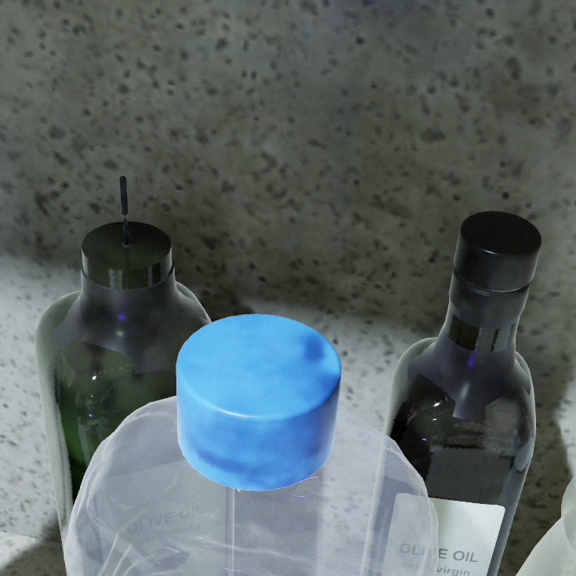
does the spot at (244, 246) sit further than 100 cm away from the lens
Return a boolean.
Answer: false
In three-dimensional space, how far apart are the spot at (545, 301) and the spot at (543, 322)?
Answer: approx. 1.1 cm
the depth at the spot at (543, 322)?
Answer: approx. 42.0 cm
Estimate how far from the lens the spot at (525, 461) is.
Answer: approx. 36.1 cm
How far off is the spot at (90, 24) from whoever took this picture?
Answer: approx. 38.9 cm
